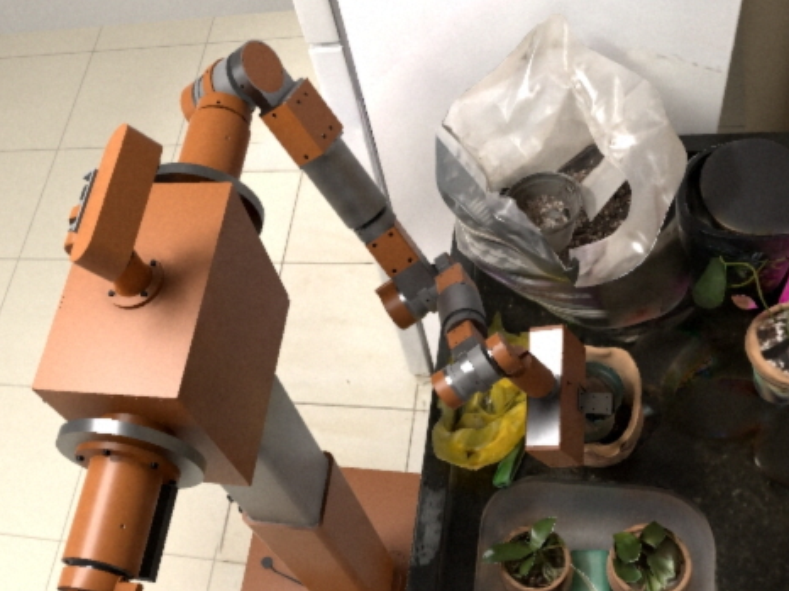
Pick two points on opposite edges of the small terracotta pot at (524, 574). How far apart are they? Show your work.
True size ≈ 10.5 cm
Edge pixels: (501, 579), (568, 550)
Size in pixels = √((568 − 501)² + (579 − 550)²) = 73 px
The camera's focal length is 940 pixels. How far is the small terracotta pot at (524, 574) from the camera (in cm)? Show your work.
Distance from the camera = focal length × true size ÷ size in pixels = 940 × 10.5 ÷ 73 = 135.2 cm
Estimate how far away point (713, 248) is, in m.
1.334
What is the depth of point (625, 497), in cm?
139.7
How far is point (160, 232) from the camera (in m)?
1.054
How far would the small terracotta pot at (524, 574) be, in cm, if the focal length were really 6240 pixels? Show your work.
Distance from the camera = focal length × true size ÷ size in pixels = 6240 × 10.5 ÷ 73 = 897.5 cm
